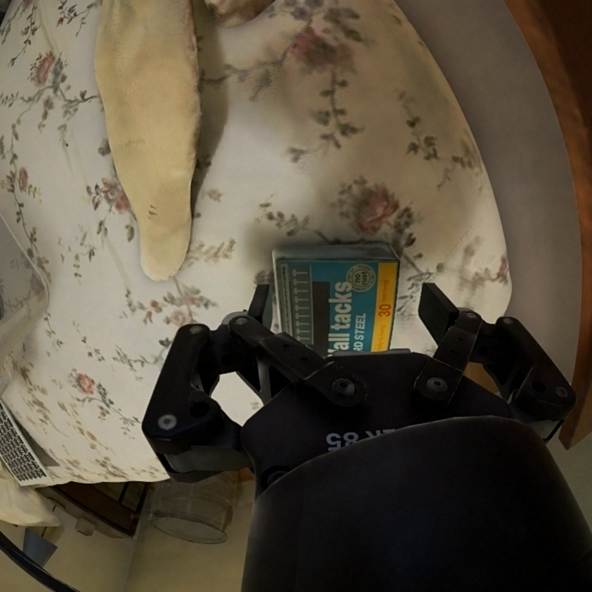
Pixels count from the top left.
[request] is the cream cloth at (159,55) further away than 7.3 cm from cam
[1] Yes
[2] No
[reply] 1
[request] Need depth of the checkerboard calibration board at (11,447) from the camera.
[1] 24.0 cm
[2] 36.2 cm
[3] 82.2 cm
[4] 54.5 cm
[reply] 2
[request] what is distance between the cream cloth at (159,55) and point (198,516)
[1] 152.7 cm
[2] 74.3 cm
[reply] 1
[request] please estimate depth for point (130,415)
[1] 52.7 cm
[2] 28.5 cm
[reply] 2
[request] How far apart, point to point, are the checkerboard calibration board at (11,447) and point (475,324)?
[1] 82.8 cm
[2] 49.4 cm
[reply] 1
[request] How much distance lies between point (181,183) and point (486,395), point to point?
[1] 38.1 cm
[2] 18.1 cm
[reply] 2
